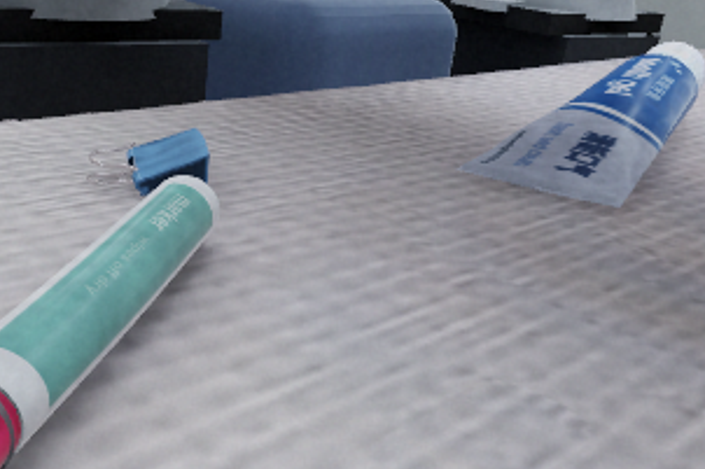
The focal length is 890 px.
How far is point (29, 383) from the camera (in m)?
0.126
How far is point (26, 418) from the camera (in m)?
0.124
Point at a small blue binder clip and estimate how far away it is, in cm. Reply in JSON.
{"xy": [185, 155], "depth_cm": 25.6}
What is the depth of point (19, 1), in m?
0.471
